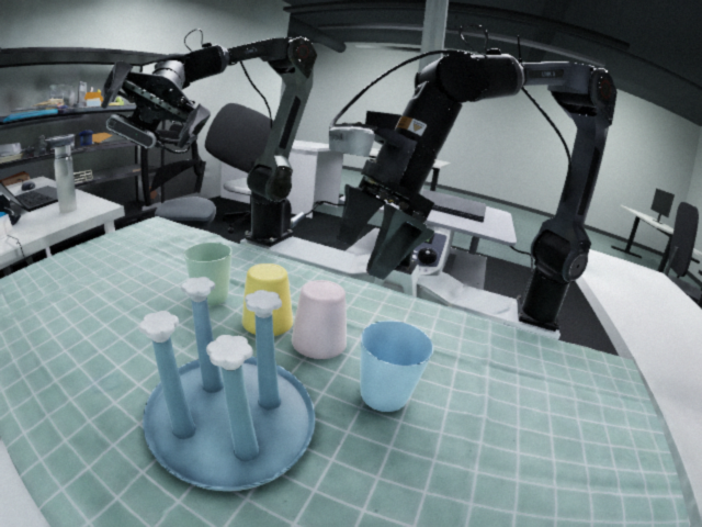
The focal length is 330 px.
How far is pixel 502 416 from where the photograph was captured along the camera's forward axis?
0.337 meters

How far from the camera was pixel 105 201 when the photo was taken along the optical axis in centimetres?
95.3

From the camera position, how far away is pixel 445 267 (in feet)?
3.030

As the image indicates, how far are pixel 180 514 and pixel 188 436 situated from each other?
84 mm

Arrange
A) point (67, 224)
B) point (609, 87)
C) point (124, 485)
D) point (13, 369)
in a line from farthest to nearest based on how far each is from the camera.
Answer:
point (67, 224) → point (609, 87) → point (13, 369) → point (124, 485)

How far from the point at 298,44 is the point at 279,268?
0.440 meters

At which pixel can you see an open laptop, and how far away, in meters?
(41, 193), 0.967 meters

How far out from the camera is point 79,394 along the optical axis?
0.883 ft

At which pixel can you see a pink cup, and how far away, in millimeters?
[327, 342], 404 millimeters

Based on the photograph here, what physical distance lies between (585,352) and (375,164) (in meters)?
0.483

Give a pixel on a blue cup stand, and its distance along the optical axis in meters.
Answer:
(239, 445), 0.246 meters

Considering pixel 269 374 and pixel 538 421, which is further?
pixel 538 421

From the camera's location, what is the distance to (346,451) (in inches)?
11.29

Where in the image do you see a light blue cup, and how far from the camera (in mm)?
[391, 387], 310 mm

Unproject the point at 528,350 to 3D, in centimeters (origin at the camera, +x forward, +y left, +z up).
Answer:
(46.4, -28.5, -14.0)

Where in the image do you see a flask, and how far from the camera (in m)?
(67, 178), 0.772 m

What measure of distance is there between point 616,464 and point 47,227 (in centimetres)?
135.3

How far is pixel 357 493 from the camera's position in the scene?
0.244 m

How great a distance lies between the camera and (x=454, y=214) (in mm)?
936

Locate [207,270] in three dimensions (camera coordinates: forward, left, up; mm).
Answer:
(446, 207, -10)

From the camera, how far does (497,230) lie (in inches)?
34.00

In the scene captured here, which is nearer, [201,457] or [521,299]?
[201,457]
